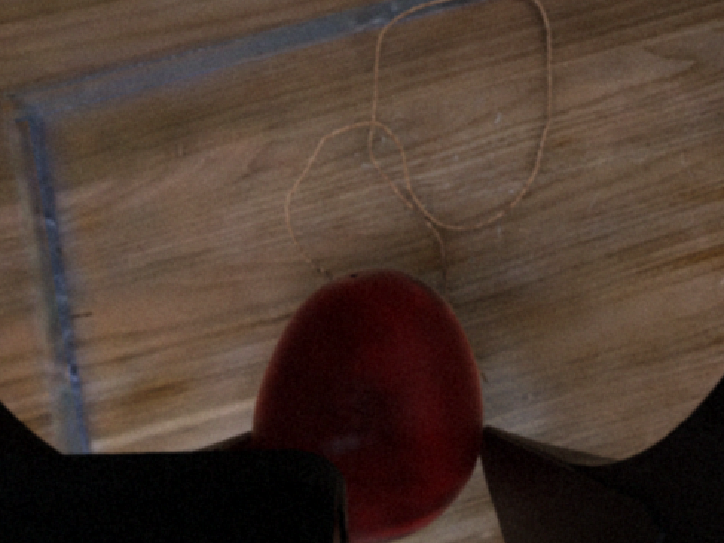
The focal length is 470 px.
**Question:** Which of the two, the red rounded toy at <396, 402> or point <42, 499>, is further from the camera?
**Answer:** The red rounded toy at <396, 402> is more distant.

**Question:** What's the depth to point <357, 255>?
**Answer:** It's roughly 316 millimetres from the lens.

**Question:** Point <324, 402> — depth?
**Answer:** Roughly 127 millimetres.

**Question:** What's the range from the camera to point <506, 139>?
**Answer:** I'd estimate 329 millimetres.

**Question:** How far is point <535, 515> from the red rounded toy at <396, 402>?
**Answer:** approx 42 millimetres

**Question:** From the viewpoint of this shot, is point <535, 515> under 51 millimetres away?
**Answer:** no

